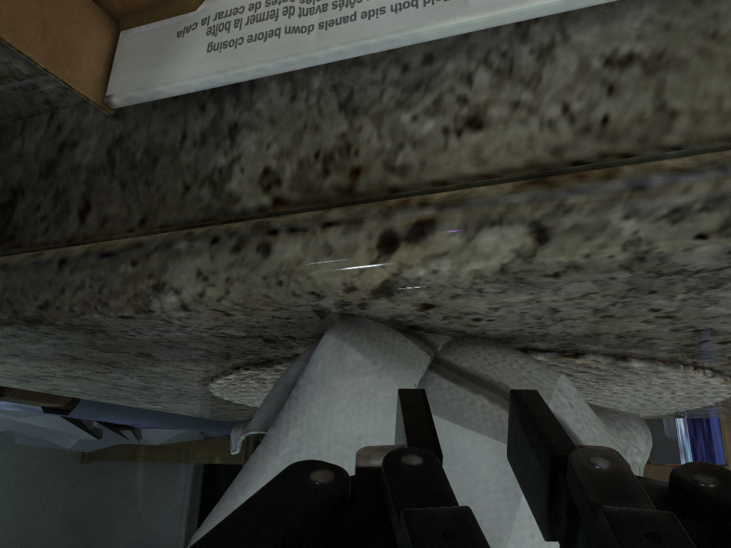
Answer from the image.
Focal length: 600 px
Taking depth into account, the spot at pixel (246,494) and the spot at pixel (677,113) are 0.198 m apart.
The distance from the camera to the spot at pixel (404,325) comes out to 0.262 m.
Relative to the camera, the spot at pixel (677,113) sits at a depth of 0.194 m.
